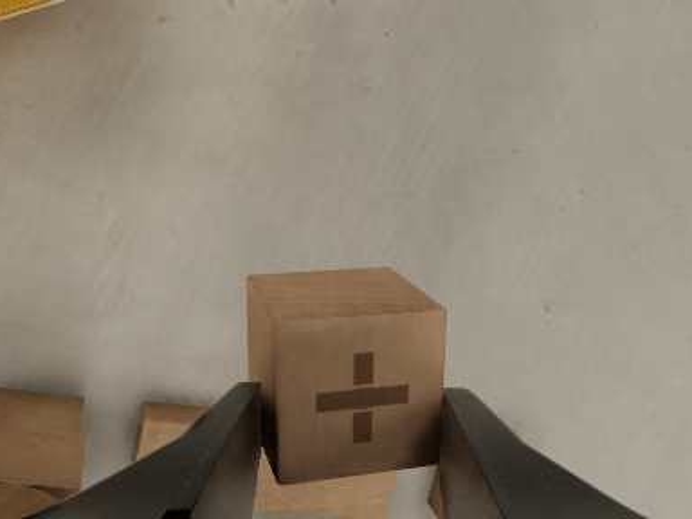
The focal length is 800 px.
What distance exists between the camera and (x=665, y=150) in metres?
0.30

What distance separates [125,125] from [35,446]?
9.8cm

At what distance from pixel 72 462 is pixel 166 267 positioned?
69 mm

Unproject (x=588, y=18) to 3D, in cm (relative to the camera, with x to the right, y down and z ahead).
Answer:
(8.3, -8.2, 27.5)

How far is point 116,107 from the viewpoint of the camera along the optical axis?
9.54 inches

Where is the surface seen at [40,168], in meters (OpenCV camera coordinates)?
(-0.092, -0.028, 0.241)

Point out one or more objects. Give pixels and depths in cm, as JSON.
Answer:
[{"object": "wood cube", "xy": [350, 402], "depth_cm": 13.5}]

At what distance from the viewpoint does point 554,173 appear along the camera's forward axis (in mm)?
286

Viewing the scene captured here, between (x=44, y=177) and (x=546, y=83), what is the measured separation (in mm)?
169

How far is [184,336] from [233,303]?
0.063ft

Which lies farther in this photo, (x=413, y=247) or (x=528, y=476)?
(x=413, y=247)

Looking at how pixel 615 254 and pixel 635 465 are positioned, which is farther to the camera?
pixel 635 465

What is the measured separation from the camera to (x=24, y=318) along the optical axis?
25.1 cm

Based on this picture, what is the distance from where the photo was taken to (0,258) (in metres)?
0.24

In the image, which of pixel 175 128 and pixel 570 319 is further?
pixel 570 319

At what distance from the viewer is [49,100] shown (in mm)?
237

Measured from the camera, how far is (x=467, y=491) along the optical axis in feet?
0.36

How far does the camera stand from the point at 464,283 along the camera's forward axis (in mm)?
288
